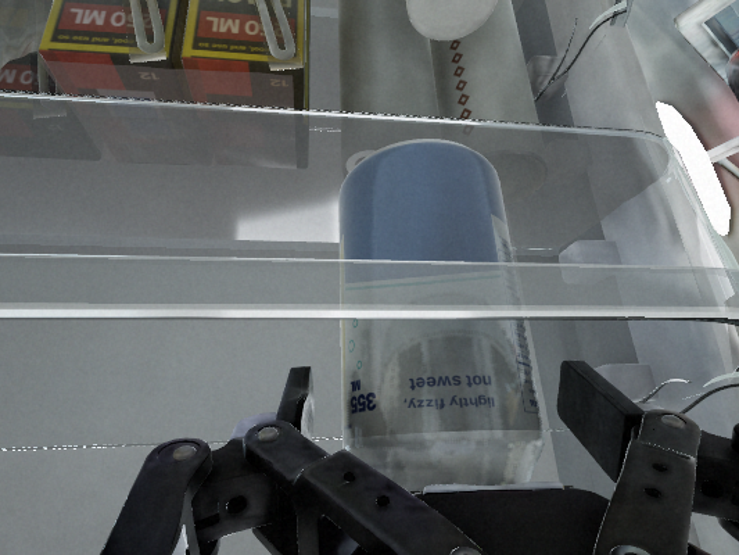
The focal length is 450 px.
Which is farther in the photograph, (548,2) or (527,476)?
(548,2)

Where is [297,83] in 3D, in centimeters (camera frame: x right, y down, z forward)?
(-3.3, -8.8, 20.4)

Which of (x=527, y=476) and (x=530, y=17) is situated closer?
(x=527, y=476)

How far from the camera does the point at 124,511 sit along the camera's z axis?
0.084 m

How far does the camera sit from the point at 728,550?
0.166 m

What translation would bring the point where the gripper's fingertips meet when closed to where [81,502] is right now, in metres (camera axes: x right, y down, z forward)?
(-0.152, 0.065, 0.031)

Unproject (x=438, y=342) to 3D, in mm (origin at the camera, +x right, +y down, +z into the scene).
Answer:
(20, 19, 131)

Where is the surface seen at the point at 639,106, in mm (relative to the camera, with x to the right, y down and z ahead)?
(130, -82, 218)

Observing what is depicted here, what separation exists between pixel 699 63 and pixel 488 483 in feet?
2.084

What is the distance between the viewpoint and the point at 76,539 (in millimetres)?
196

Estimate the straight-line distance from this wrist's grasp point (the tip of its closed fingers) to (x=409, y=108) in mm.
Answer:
134

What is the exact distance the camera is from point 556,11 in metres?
0.280

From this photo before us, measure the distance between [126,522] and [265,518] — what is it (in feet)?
0.112

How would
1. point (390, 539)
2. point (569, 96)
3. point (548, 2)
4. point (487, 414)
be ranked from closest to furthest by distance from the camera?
point (390, 539) < point (487, 414) < point (569, 96) < point (548, 2)

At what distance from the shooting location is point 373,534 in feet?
0.241

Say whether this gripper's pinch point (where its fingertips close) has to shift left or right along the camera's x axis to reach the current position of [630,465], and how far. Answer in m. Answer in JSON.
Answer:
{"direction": "right", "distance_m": 0.030}

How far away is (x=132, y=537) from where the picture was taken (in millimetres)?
78

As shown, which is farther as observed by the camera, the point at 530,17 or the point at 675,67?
the point at 675,67

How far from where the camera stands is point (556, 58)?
0.885 feet

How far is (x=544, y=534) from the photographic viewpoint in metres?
0.082

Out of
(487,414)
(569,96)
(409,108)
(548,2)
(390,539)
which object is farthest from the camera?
(548,2)

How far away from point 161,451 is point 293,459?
31mm

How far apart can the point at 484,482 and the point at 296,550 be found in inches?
2.09

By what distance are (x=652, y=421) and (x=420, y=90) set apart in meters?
0.186

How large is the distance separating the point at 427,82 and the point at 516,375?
0.173m

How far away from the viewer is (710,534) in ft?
0.564

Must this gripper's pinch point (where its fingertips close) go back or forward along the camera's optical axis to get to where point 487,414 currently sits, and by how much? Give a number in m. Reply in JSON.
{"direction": "back", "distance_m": 0.045}
